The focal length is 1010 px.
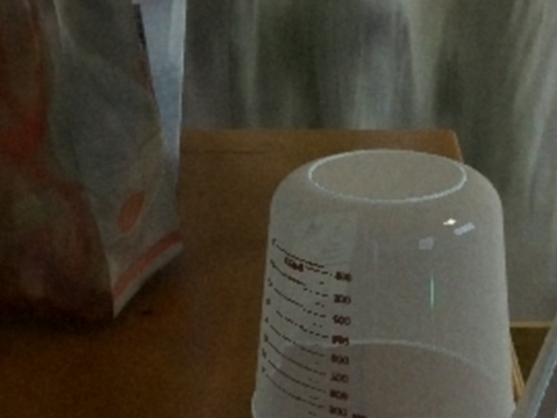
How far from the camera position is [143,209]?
62.1cm

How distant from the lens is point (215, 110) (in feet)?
4.842

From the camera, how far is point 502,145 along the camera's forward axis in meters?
1.434

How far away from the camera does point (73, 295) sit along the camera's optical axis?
58.6 centimetres

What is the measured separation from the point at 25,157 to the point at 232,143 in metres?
0.397

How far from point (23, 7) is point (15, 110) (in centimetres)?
5.9

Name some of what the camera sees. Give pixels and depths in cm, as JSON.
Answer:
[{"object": "clear plastic measuring jug", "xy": [419, 281], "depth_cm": 42.7}]

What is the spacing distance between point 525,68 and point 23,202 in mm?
994

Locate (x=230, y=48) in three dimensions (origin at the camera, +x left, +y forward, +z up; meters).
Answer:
(0.069, 1.440, 0.230)

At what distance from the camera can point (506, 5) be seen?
1365 mm

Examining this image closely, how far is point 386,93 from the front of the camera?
56.43 inches

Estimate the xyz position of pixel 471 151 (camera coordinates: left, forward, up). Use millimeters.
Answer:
(-277, 1456, 83)

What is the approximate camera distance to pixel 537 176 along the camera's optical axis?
147.7cm

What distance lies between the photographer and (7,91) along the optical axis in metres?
0.538
